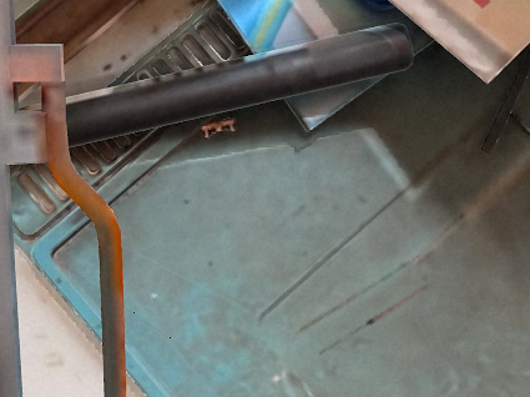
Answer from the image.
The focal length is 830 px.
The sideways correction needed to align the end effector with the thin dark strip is 9 cm right.
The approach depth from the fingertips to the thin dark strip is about 17 cm.
